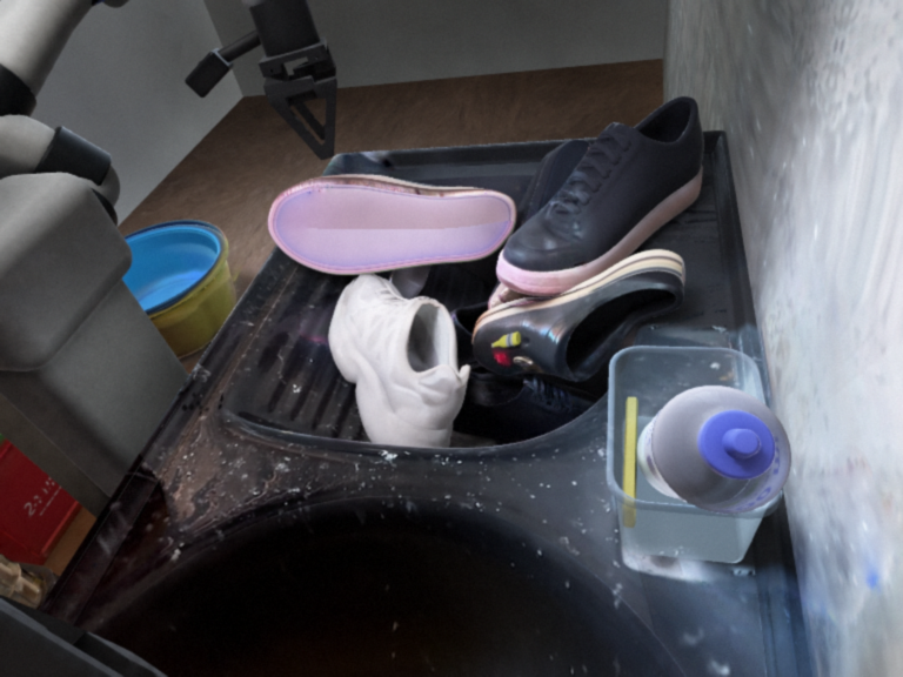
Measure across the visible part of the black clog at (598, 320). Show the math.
True size ≈ 22.2 cm
Endpoints: (481, 365), (684, 289)
Apparent size = √((684 − 481)² + (365 − 289)²) = 217 px
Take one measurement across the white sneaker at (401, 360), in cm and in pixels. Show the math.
True size ≈ 12.1 cm
Endpoints: (348, 381), (455, 341)
Apparent size = √((455 − 348)² + (381 − 341)²) = 114 px
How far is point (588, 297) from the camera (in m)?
0.57
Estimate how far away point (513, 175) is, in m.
0.81
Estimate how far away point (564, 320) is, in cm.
57.5
